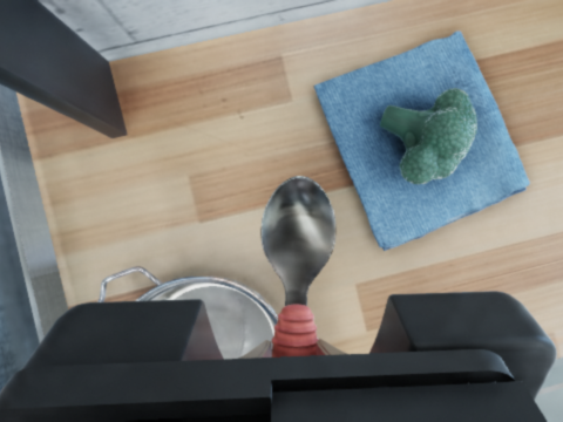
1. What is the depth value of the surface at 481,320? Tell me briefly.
That's 4.8cm.
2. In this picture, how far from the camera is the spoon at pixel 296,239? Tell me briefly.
It's roughly 16.0cm from the lens.
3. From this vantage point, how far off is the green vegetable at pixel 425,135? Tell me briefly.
The green vegetable at pixel 425,135 sits about 19.2cm away.
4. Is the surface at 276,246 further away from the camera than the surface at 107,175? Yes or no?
no
